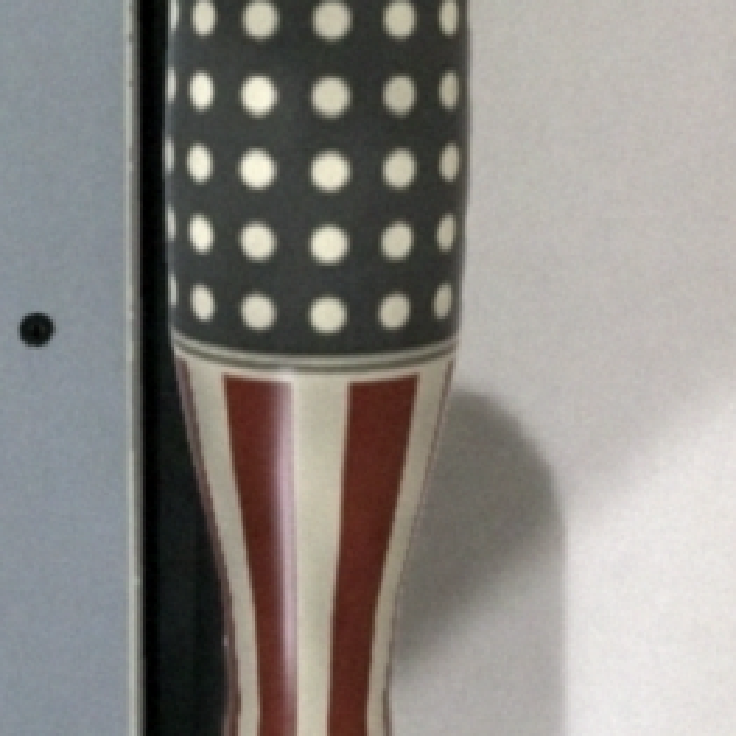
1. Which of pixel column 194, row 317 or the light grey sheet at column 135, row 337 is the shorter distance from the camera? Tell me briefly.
The nearer one is pixel column 194, row 317.
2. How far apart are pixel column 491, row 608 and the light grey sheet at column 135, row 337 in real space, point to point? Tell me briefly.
Straight line: 90 millimetres.
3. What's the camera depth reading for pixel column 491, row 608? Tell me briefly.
Close to 288 millimetres.
